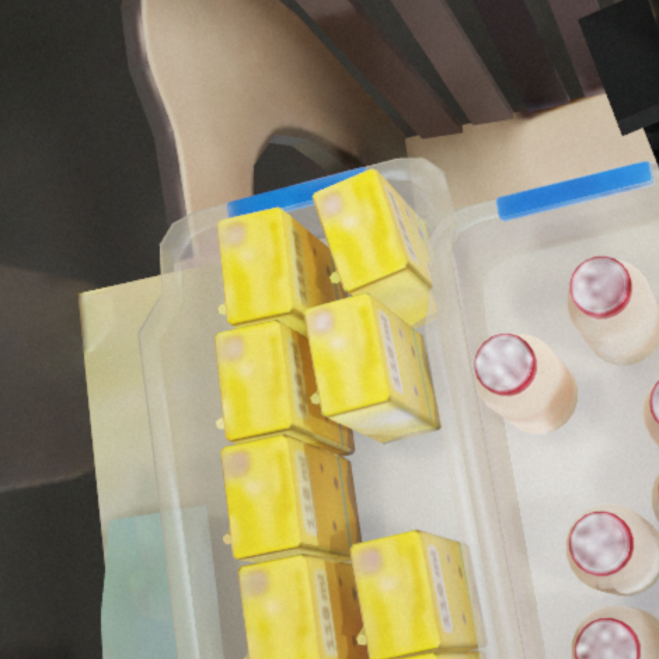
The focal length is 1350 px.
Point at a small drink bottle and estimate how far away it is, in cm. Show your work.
Pixel: (544, 401)
Opposite edges: (495, 412), (554, 353)
Apparent size = √((554 - 495)² + (412 - 353)²) = 83 px
Physical size ≈ 3.6 cm
Distance = focal length · physical size / apparent size = 1350 · 3.6 / 83 = 58.6 cm
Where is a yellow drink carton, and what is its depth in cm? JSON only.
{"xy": [347, 344], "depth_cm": 57.1}
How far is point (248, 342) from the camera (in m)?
0.580
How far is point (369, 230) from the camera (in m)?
0.579
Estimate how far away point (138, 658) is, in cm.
62.7
